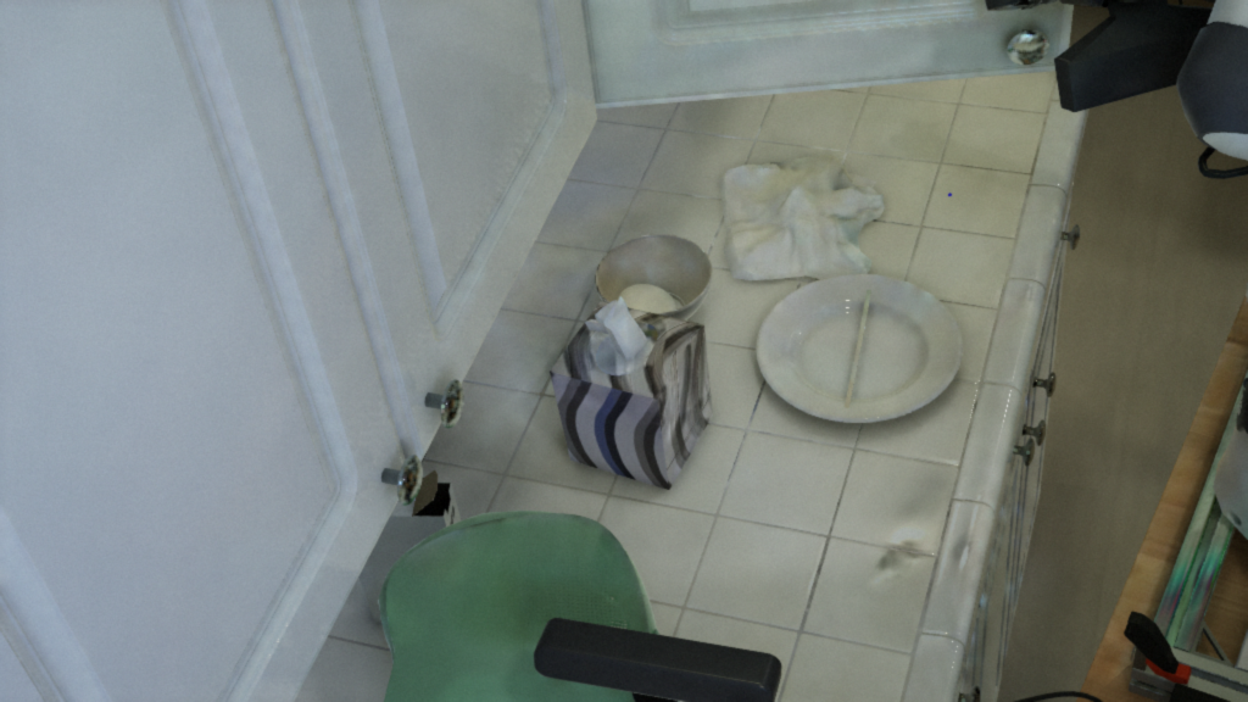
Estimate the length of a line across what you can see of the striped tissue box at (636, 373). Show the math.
Real size ≈ 16.7 cm
Edges: (607, 471), (655, 313)
Apparent size = √((655 - 607)² + (471 - 313)²) = 165 px
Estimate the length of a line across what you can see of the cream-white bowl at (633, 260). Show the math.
Real size ≈ 12.7 cm
Edges: (600, 260), (710, 284)
Apparent size = √((710 - 600)² + (284 - 260)²) = 113 px
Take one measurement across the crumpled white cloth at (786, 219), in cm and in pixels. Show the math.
Real size ≈ 17.9 cm
Edges: (725, 225), (883, 211)
Apparent size = √((883 - 725)² + (225 - 211)²) = 159 px
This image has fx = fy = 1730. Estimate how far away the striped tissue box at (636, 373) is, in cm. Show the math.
Distance = focal length × real size / apparent size = 1730 × 16.7 / 165 = 175.1 cm
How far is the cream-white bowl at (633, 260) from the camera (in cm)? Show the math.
Distance = focal length × real size / apparent size = 1730 × 12.7 / 113 = 194.4 cm
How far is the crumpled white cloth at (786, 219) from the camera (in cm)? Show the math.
Distance = focal length × real size / apparent size = 1730 × 17.9 / 159 = 194.8 cm
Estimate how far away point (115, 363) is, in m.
0.768
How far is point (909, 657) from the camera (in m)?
1.550
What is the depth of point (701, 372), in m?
1.713
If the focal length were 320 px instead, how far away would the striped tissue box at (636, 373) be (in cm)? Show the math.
Distance = focal length × real size / apparent size = 320 × 16.7 / 165 = 32.4 cm
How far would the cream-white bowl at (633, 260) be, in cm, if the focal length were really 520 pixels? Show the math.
Distance = focal length × real size / apparent size = 520 × 12.7 / 113 = 58.4 cm
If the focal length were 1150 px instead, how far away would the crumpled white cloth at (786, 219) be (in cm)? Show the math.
Distance = focal length × real size / apparent size = 1150 × 17.9 / 159 = 129.5 cm
